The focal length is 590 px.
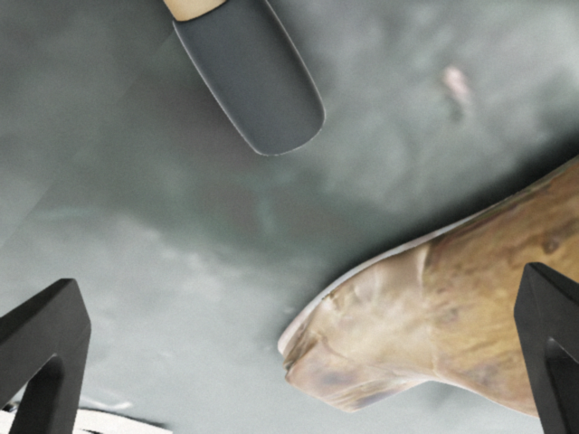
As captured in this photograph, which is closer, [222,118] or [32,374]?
[32,374]

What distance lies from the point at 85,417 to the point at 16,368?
13.54 inches

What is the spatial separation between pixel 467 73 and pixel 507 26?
0.022m

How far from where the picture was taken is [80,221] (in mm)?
281

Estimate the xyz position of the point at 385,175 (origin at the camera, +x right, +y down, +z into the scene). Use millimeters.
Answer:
(44, -19, 267)

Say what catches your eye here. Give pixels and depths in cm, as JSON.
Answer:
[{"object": "hammer", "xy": [242, 81], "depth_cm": 20.2}]

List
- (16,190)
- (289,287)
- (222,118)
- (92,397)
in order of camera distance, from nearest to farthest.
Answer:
(222,118) → (16,190) → (289,287) → (92,397)

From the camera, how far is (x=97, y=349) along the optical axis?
1.160 feet

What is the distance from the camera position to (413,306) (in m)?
0.275

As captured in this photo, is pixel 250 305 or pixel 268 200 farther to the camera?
pixel 250 305

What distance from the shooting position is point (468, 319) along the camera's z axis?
0.261 meters

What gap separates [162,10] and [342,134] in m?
0.088

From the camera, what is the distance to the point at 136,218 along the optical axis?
280 mm

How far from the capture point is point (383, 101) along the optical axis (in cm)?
23.9

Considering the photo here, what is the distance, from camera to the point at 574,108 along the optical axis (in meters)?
0.244

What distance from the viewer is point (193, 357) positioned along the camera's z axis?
362mm

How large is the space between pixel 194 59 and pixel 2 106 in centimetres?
9.0

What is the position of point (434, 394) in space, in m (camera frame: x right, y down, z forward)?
(0.100, 0.122, 0.402)
